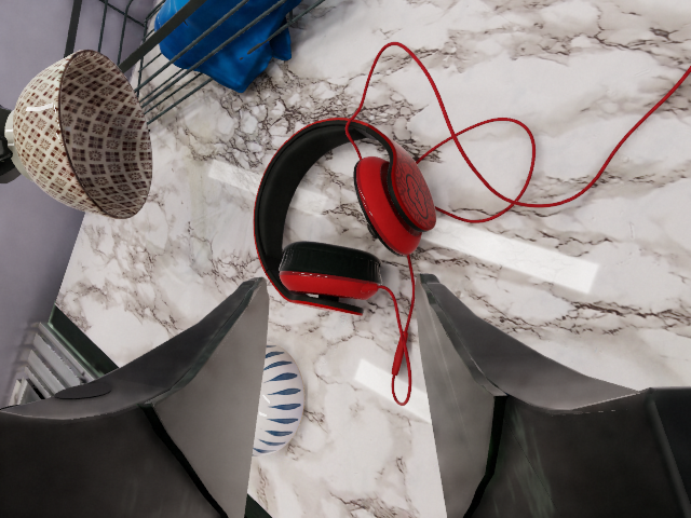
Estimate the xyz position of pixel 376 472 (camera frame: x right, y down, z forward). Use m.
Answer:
(0.027, 0.185, 0.429)

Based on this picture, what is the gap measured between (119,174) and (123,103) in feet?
0.185

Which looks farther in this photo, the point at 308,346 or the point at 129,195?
the point at 308,346

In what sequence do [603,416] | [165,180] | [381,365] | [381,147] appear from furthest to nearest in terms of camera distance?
[165,180]
[381,147]
[381,365]
[603,416]

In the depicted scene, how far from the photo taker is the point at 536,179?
15.23 inches

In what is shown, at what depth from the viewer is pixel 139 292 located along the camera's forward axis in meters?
0.661

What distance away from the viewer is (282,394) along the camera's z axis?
0.462 meters

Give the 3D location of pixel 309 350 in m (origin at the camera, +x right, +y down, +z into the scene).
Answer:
(-0.036, 0.090, 0.488)

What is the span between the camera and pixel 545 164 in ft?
1.261

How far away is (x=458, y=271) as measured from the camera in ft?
1.353

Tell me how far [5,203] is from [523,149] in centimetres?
71.8

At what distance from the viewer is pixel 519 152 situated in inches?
15.63

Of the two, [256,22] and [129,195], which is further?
[256,22]

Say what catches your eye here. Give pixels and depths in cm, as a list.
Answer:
- red headphone cable [539,205]: 35.6 cm
- red headphones [309,269]: 38.9 cm
- dark wire dish rack [125,67]: 52.5 cm

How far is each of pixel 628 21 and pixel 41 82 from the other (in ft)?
1.341

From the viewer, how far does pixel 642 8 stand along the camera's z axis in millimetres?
361

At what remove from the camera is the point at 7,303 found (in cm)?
76.7

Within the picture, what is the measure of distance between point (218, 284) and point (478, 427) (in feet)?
1.723
